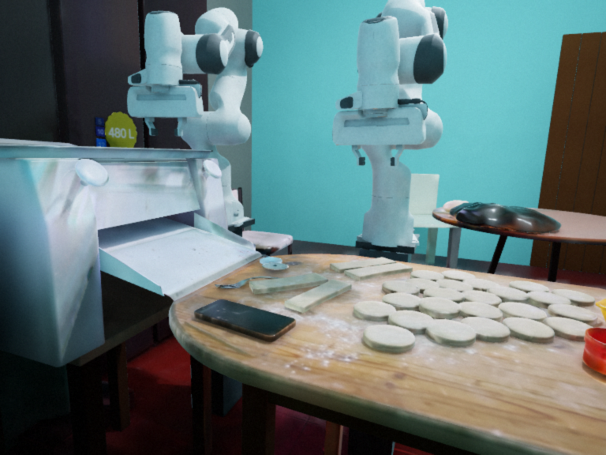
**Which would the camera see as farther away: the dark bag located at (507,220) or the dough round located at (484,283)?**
The dark bag

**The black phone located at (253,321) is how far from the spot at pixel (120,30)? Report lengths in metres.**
About 1.481m

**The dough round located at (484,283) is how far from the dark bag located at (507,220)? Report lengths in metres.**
About 0.807m

